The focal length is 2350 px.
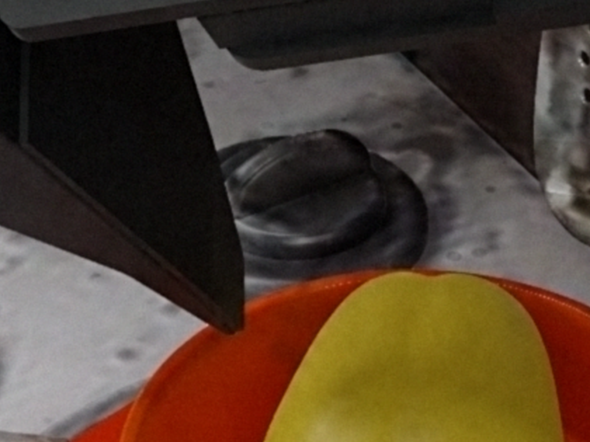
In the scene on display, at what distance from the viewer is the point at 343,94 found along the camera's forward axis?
50.5cm

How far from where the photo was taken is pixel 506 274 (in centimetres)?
45.5

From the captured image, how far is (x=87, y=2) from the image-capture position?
233 millimetres

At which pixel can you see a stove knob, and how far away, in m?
(311, 212), 0.453 m

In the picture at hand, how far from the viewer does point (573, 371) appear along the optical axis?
0.374 meters

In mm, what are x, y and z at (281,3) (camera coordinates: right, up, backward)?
(-1, 21, -230)

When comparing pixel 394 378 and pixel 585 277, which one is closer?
pixel 394 378

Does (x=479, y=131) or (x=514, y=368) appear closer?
(x=514, y=368)

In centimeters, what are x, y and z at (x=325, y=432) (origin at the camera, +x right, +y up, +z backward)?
(0.4, -2.9, -32.3)

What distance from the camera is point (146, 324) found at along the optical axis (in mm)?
443

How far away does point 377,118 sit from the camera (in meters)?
0.498

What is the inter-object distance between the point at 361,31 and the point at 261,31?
1.0cm

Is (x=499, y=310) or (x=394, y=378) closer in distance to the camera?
(x=394, y=378)

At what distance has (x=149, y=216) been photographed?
291 millimetres

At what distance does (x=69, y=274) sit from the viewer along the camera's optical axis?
0.456 m

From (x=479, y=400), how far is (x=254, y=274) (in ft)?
0.414

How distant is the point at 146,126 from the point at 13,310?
0.520 ft
